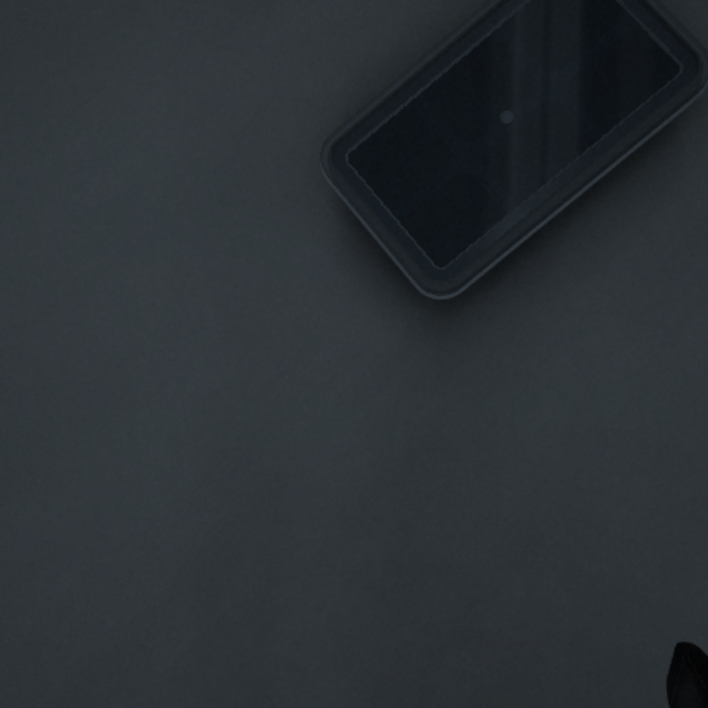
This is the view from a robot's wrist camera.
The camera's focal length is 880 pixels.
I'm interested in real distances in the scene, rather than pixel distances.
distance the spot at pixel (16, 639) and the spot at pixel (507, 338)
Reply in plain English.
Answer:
It's about 0.213 meters.
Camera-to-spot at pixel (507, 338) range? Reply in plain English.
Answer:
Looks like 0.308 meters.
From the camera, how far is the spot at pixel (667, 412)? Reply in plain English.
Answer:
0.297 meters from the camera.
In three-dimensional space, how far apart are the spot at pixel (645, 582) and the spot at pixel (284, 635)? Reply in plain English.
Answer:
roughly 0.125 meters
